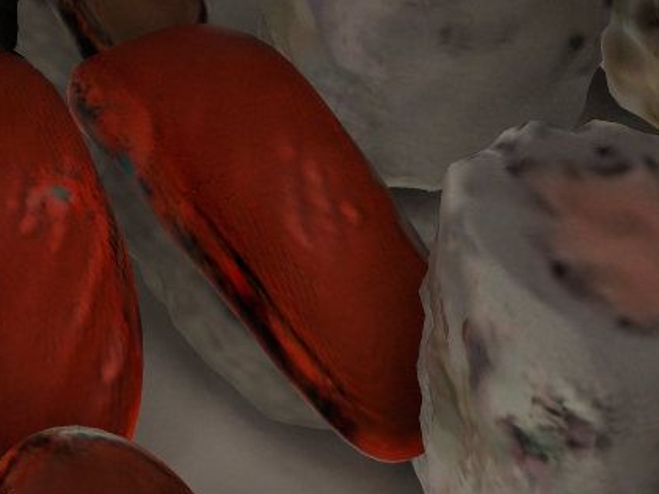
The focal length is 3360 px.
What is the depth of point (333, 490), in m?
0.38
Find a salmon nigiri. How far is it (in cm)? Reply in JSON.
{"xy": [209, 149], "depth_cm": 37.6}
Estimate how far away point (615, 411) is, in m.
0.34
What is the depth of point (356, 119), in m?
0.40
